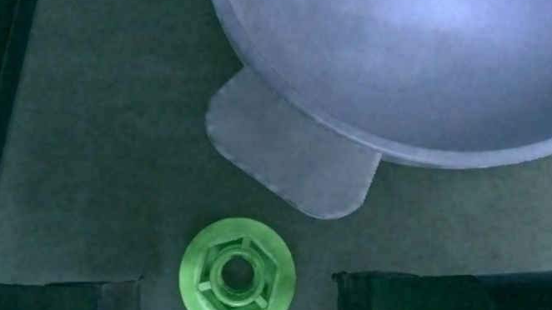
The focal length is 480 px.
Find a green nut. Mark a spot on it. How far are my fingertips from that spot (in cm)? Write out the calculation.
Where the fingertips would meet: pixel (237, 290), depth ≈ 13.3 cm
Green nut: pixel (259, 302), depth ≈ 14.0 cm
Forward = object depth - fingertip depth = 14.0 - 13.3 = 0.7 cm
Right of the fingertips ≈ 0.6 cm
Down from the fingertips ≈ 0.6 cm
Distance = √(forward² + right² + down²) = √(0.7² + 0.6² + 0.6²) = 1.1 cm
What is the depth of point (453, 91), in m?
0.155
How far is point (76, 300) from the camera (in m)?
0.096
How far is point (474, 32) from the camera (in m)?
0.162
